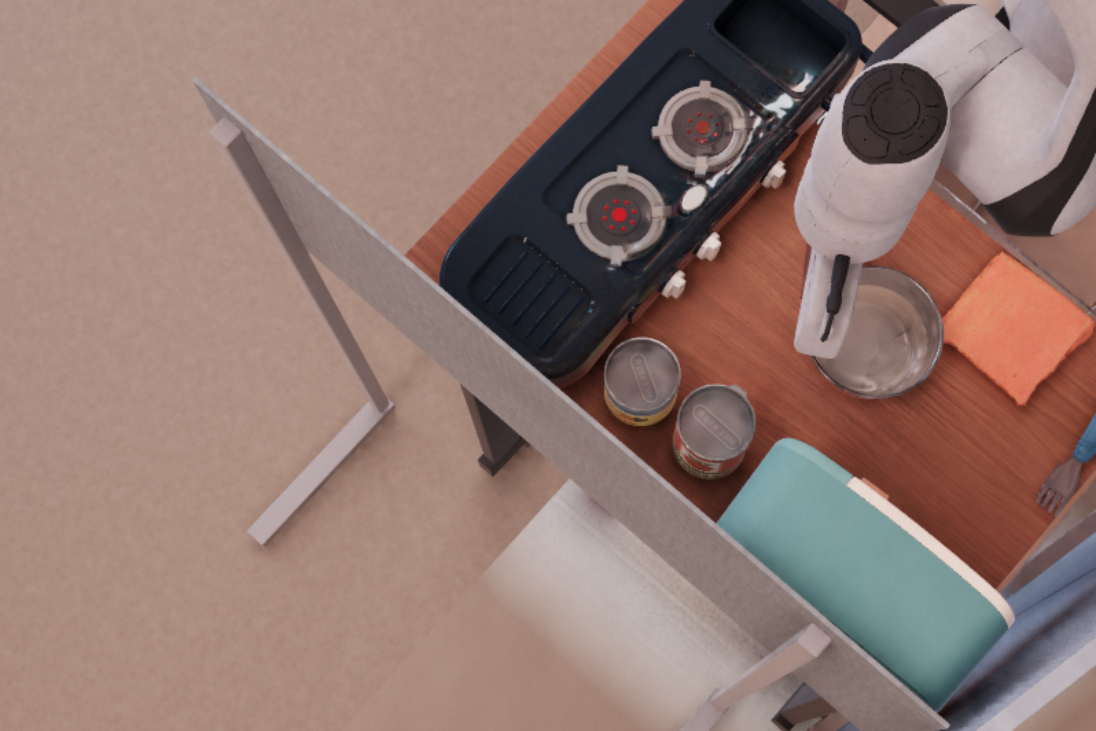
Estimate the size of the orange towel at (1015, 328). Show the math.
Physical size: about 10.5 cm
Edges: (968, 288), (1058, 365)
Apparent size = sqrt((1058 - 968)^2 + (365 - 288)^2) = 118 px
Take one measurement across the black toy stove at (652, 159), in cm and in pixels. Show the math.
Physical size: about 16.8 cm
Edges: (586, 99), (724, 224)
Apparent size = sqrt((724 - 586)^2 + (224 - 99)^2) = 186 px
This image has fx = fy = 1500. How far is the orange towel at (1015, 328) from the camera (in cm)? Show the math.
Depth = focal length * physical size / apparent size = 1500 * 10.5 / 118 = 133.5 cm
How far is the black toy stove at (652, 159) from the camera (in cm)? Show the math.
Depth = focal length * physical size / apparent size = 1500 * 16.8 / 186 = 135.5 cm
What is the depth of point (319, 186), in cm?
116.3
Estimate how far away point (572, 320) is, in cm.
130.7
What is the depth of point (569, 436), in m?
1.239
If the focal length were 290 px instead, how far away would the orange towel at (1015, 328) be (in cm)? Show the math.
Depth = focal length * physical size / apparent size = 290 * 10.5 / 118 = 25.8 cm
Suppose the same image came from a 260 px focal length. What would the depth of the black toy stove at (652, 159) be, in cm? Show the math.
Depth = focal length * physical size / apparent size = 260 * 16.8 / 186 = 23.5 cm
